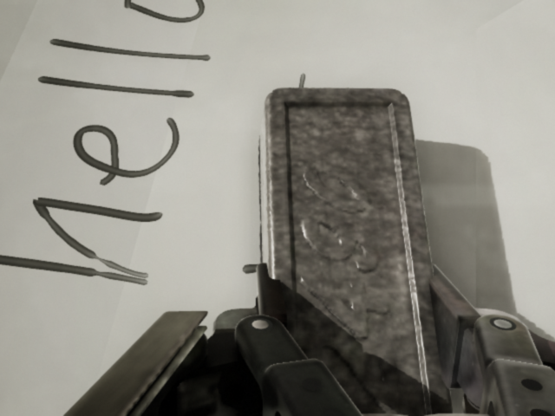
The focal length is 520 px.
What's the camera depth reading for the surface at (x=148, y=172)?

approximately 19.9 centimetres

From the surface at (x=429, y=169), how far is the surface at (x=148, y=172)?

approximately 11.1 centimetres

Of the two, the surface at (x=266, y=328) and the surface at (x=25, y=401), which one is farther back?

the surface at (x=25, y=401)

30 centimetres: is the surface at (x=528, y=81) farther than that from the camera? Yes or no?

no

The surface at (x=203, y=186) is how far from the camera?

approximately 19.8 centimetres

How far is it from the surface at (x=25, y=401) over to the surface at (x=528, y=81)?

approximately 23.2 centimetres

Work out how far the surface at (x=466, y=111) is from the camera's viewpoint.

approximately 21.9 centimetres

